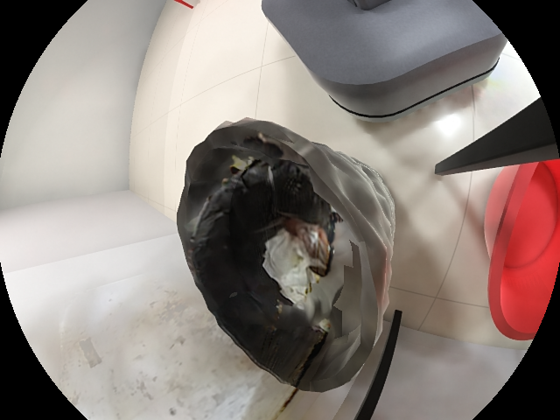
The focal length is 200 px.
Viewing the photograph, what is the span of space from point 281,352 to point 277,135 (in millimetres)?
411

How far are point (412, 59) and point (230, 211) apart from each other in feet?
1.530

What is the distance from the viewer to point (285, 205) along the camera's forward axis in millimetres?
325

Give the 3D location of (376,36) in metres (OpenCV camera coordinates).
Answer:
(0.174, -0.312, 0.223)

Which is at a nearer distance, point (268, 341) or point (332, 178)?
point (332, 178)

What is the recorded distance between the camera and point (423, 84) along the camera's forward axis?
25.4 cm

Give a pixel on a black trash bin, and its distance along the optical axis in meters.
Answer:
(257, 230), 0.381 meters

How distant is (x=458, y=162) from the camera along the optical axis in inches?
7.88

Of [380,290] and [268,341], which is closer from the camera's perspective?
[380,290]

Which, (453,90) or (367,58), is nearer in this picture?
(367,58)

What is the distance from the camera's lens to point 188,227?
342 millimetres

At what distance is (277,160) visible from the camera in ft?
0.964

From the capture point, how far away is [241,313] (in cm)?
40.3

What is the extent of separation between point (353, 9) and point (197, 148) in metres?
0.412

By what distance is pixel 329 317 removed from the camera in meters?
0.310

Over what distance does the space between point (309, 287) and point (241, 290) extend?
0.184 m

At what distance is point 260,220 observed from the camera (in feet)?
1.221

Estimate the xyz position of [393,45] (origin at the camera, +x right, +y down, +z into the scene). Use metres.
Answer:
(0.196, -0.284, 0.214)
